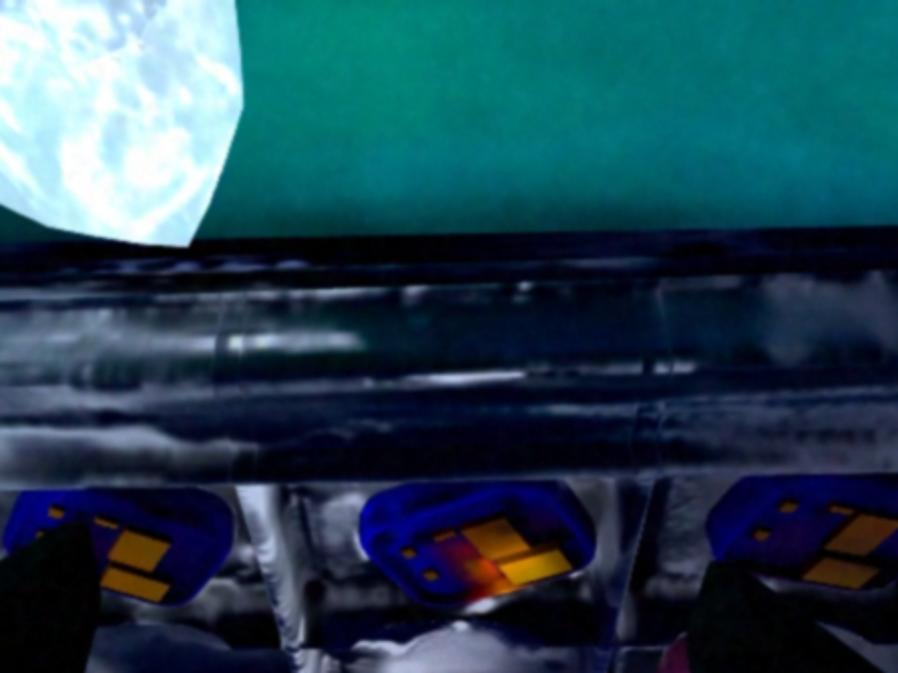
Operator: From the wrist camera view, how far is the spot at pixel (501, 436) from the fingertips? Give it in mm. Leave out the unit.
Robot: 44
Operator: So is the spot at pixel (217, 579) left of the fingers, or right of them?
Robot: left
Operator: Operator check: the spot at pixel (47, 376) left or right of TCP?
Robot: left
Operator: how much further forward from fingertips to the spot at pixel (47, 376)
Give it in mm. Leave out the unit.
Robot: 38
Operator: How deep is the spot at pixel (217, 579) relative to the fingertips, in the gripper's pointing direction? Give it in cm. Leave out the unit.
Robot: 6.2
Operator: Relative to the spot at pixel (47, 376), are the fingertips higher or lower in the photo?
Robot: lower
